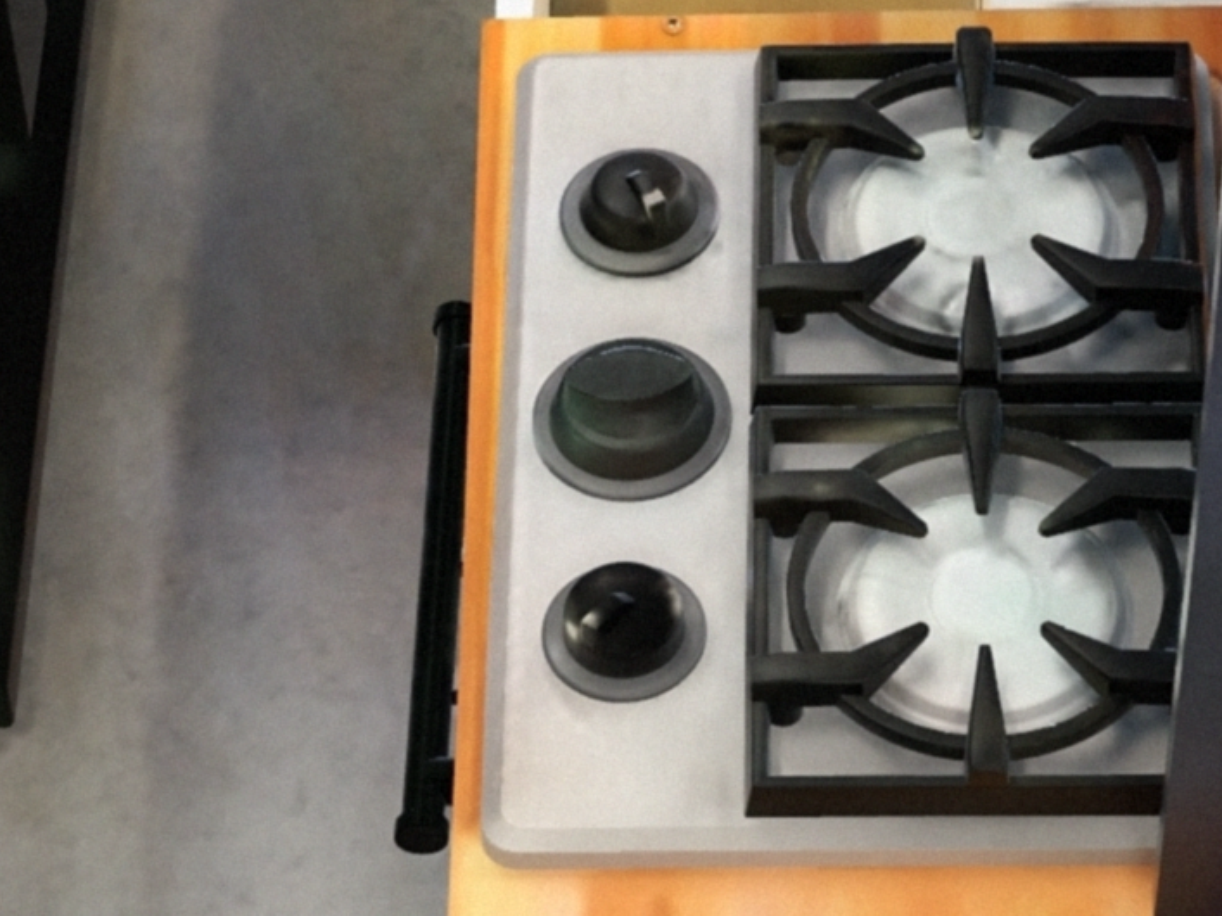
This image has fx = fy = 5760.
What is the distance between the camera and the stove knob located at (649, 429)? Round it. 1.7 meters
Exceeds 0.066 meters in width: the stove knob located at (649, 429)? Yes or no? no
